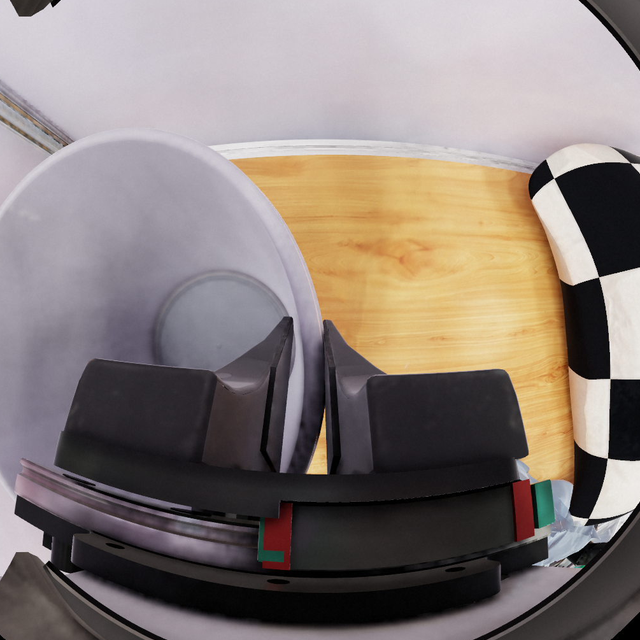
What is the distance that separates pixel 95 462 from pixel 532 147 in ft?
1.968

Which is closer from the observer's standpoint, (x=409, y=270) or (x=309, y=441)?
(x=309, y=441)

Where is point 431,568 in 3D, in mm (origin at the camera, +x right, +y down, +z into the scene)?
(14, 31, 29)

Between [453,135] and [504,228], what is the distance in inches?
6.28

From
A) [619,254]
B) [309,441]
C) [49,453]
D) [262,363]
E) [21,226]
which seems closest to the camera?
[262,363]

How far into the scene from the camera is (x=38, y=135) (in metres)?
0.227

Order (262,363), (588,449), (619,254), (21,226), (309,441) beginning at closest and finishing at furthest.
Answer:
(262,363) → (309,441) → (21,226) → (619,254) → (588,449)

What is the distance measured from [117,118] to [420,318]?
1.594 ft

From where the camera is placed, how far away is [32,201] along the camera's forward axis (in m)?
0.131

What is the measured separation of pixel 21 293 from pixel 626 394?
676 millimetres

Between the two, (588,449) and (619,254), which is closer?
(619,254)

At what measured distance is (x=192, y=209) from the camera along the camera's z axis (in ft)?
0.678

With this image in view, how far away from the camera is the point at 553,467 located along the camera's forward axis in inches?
16.76

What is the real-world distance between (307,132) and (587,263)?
0.429m

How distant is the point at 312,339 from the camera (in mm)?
115

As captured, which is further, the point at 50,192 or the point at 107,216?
the point at 107,216

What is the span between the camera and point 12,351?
0.158m

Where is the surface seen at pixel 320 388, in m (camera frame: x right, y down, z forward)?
(0.000, 0.026, 0.116)

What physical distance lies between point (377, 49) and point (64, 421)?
0.449 meters

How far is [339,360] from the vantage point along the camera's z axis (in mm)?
96

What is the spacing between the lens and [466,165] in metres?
0.404

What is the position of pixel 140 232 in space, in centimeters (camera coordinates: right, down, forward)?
(-15.8, -7.5, 23.7)

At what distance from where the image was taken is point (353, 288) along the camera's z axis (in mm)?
399
